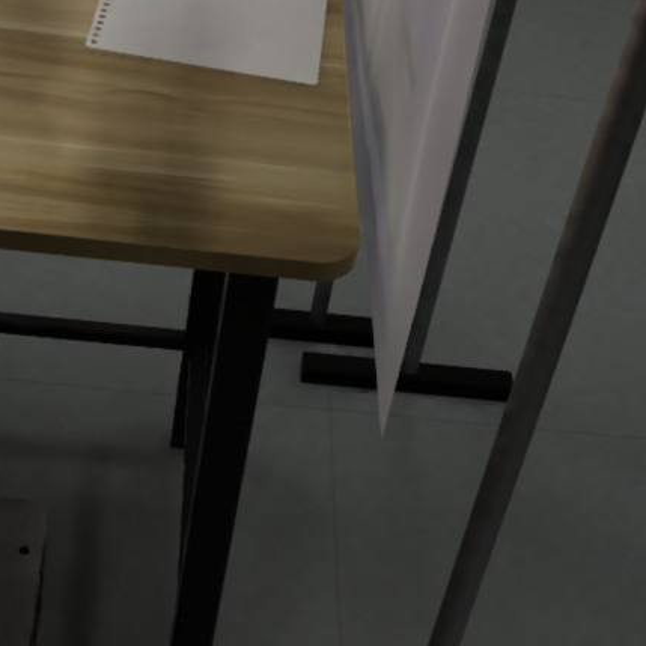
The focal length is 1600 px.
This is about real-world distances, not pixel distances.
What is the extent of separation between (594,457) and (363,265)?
1.456 ft

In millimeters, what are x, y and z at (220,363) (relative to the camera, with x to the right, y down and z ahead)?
(-77, 30, 1201)

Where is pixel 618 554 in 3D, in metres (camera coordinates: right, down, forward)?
(0.358, 0.281, 1.945)

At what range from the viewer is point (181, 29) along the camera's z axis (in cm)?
127.5

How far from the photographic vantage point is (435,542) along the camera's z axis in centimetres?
191.4

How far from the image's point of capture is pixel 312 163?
1.171m

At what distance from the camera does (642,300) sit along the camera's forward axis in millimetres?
2324

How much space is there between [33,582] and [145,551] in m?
0.455

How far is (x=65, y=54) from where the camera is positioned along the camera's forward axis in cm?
122.6

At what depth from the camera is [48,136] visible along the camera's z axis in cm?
114.6

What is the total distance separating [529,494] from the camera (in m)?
1.997

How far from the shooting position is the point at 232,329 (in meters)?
1.178

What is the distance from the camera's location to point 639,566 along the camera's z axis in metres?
1.936

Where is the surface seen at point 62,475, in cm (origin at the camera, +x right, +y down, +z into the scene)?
(-30.8, 18.0, 190.2)
